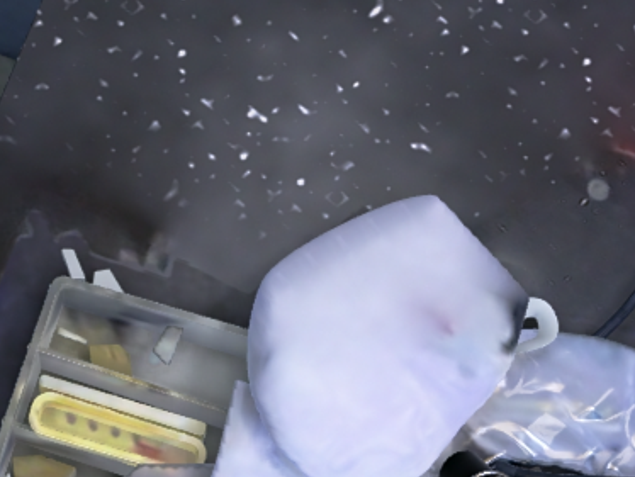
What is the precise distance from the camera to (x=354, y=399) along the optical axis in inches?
43.78

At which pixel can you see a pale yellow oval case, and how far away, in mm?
(61, 423), 1157 mm

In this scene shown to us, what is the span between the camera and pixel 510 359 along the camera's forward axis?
3.757 ft

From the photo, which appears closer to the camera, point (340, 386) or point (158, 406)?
point (340, 386)

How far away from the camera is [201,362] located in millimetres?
1199

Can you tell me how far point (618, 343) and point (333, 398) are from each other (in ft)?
0.532

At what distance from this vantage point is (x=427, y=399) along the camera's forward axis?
3.675 feet

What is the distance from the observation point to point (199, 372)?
1.197m

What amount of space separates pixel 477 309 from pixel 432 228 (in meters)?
0.046

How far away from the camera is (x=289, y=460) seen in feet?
3.676

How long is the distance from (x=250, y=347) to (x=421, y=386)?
0.078m

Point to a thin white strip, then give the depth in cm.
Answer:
[153, 413], 115.5 cm

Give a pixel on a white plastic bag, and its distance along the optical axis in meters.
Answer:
(355, 440), 1.105 meters

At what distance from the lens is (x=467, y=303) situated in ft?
3.776

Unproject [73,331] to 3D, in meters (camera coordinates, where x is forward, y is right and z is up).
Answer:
(1.201, -0.112, -0.043)

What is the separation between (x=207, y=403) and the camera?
1.168 m

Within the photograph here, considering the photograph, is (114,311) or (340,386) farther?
(114,311)

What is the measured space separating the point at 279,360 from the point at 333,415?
0.114 ft

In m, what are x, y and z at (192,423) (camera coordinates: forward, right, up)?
(1.155, -0.055, -0.082)

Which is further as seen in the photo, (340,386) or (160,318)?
(160,318)
